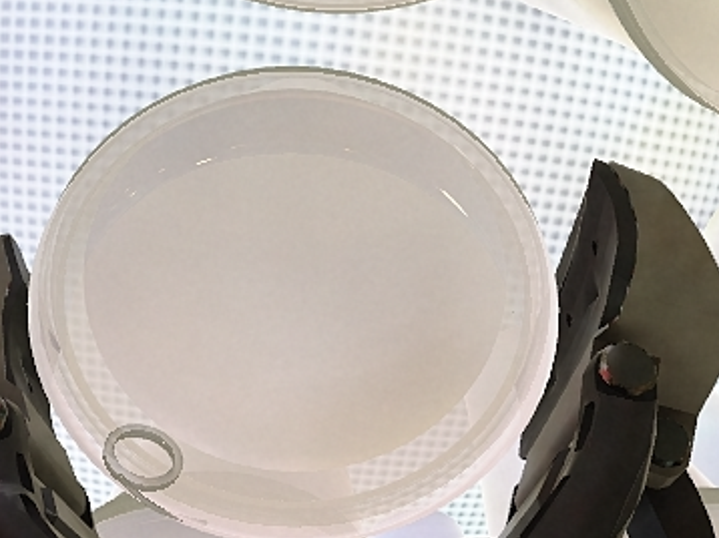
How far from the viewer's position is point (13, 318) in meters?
0.097

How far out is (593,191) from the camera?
0.308ft

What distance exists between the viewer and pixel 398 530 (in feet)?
1.027

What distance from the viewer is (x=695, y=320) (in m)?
0.079

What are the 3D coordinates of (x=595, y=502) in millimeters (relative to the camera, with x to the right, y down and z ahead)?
(25, 25, 65)

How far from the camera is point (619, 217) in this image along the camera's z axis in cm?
8.6

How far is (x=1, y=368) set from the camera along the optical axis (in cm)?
8.9

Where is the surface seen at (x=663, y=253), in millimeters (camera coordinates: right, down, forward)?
(41, -1, 82)

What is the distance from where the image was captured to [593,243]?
0.321ft

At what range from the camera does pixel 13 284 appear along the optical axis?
3.94 inches

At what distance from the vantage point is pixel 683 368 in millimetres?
83
